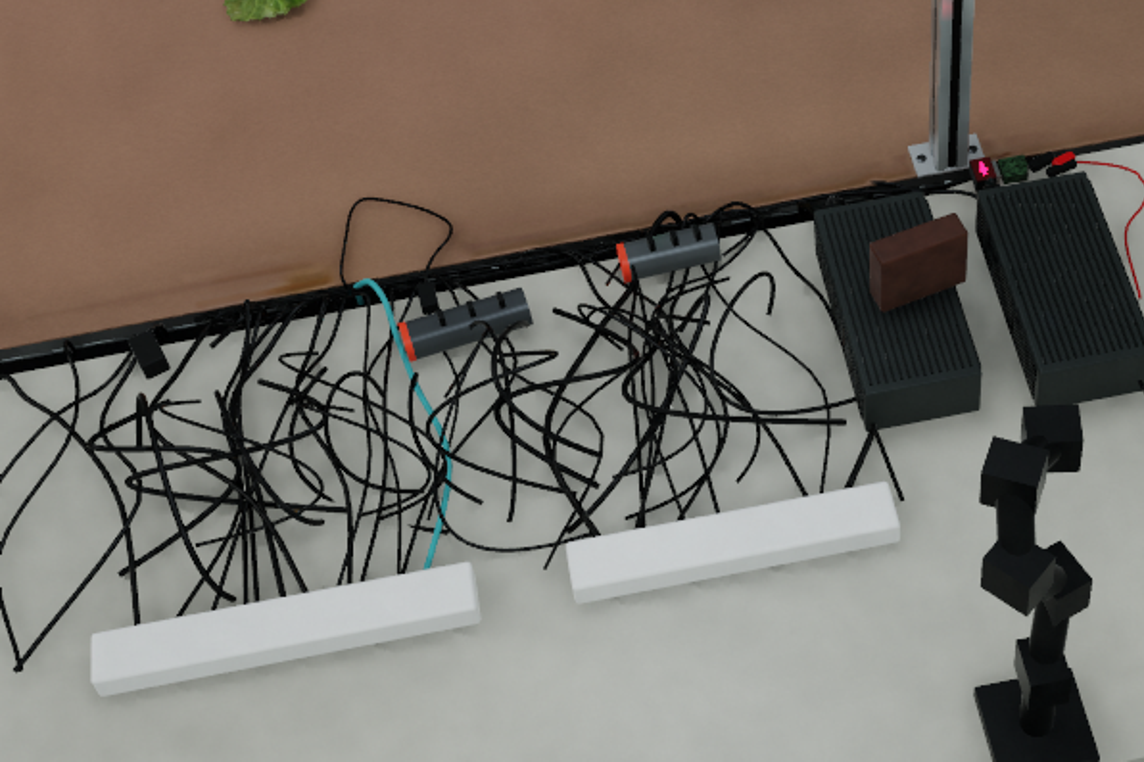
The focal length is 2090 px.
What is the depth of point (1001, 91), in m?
2.605
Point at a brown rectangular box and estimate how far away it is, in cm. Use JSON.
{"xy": [926, 273], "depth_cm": 229.3}
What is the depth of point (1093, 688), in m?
2.108
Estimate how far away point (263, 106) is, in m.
2.664
